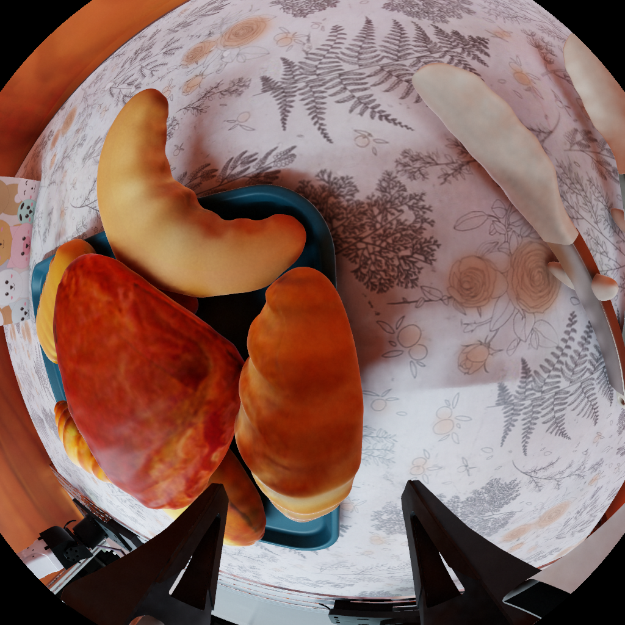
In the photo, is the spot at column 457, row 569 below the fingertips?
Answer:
Yes.
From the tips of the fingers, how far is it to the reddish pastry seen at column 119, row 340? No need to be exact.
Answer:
Approximately 10 cm.
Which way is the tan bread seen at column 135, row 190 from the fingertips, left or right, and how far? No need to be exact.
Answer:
8 cm left, approximately.
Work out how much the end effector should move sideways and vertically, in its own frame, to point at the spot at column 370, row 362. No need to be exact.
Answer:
It's 3 cm right and 3 cm up.
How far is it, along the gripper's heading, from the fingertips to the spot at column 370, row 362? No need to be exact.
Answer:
6 cm forward.
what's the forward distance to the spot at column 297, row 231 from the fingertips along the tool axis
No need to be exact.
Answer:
Close to 5 cm.
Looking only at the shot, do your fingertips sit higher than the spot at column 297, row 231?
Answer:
No.
